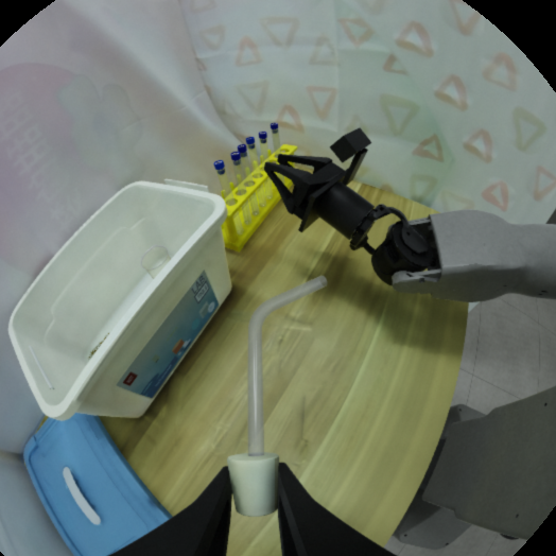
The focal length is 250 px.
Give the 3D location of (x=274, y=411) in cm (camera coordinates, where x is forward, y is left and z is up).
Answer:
(30.4, 0.3, -18.0)

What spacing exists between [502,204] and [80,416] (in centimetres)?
99.0

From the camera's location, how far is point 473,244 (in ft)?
0.730

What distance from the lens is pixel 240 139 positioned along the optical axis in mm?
660

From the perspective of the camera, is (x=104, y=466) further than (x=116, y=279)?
No

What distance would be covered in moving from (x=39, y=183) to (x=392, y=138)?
671 mm

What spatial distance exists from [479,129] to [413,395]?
1.774 ft

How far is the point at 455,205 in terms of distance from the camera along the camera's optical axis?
51.0 cm

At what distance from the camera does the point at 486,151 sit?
0.365 m

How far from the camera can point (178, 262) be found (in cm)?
24.1

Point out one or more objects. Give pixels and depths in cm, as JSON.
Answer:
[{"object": "white plastic storage box", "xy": [53, 355], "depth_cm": 25.7}, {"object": "bent tube", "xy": [252, 444], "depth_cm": 8.6}]

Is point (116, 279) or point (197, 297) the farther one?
point (116, 279)

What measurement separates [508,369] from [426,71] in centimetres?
147.9

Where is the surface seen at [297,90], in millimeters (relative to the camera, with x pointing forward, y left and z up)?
(464, -54, 434)

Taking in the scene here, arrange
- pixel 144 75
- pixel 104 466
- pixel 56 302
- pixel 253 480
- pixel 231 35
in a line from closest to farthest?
pixel 253 480 → pixel 104 466 → pixel 56 302 → pixel 144 75 → pixel 231 35

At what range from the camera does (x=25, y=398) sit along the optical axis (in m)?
0.260

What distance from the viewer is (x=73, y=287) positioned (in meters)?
0.312

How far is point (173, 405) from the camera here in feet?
1.015
